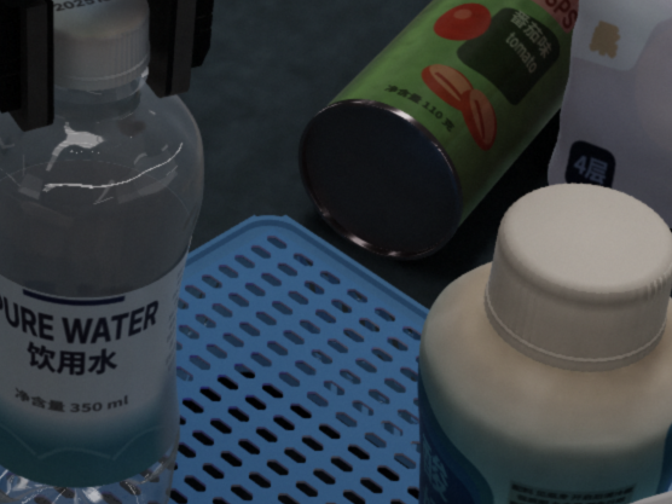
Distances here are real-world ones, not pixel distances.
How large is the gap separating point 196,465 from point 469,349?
191 millimetres

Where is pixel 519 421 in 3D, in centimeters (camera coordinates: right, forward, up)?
(3.9, 48.8, -3.6)

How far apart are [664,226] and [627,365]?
0.031 metres

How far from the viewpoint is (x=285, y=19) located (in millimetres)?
1027

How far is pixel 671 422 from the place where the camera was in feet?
1.619

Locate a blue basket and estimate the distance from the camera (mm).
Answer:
(262, 272), 739 mm

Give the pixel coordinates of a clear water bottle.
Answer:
(92,191)

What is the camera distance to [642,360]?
49.3 cm

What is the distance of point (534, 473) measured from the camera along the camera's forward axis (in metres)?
0.492

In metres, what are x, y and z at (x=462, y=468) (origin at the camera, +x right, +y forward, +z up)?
(0.028, 0.504, -0.047)

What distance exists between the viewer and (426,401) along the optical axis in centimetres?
50.9

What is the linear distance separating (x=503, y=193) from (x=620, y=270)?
0.464 metres

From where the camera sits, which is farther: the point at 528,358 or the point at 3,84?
the point at 3,84

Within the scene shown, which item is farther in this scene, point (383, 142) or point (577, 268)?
point (383, 142)

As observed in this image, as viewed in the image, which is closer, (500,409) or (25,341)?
(500,409)

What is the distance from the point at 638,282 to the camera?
18.86 inches

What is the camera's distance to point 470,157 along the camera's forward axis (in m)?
0.875

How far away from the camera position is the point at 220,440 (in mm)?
679

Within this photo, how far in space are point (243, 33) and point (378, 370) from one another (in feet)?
1.117
